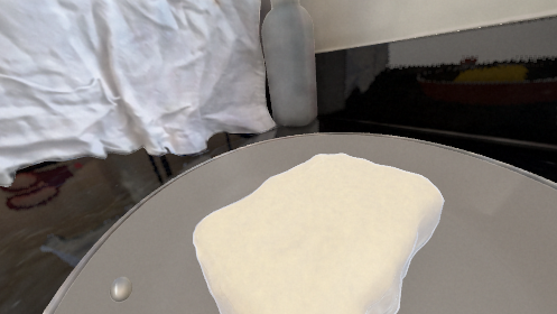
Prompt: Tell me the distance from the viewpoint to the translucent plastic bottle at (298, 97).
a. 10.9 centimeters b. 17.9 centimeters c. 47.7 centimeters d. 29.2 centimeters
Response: d.

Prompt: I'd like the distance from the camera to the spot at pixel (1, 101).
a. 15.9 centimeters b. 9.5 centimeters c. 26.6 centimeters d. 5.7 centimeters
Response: a.

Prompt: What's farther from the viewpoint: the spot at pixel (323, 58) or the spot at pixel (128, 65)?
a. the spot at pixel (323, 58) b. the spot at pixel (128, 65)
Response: a.

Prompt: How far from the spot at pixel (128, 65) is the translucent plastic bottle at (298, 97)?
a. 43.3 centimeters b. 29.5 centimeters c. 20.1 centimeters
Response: c.

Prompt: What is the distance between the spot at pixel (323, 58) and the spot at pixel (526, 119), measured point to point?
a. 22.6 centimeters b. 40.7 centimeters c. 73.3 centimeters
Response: a.

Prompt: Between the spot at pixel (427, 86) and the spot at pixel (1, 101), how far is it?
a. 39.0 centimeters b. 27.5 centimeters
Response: a.

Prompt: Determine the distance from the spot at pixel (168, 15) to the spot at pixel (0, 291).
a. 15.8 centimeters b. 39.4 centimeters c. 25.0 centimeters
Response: c.

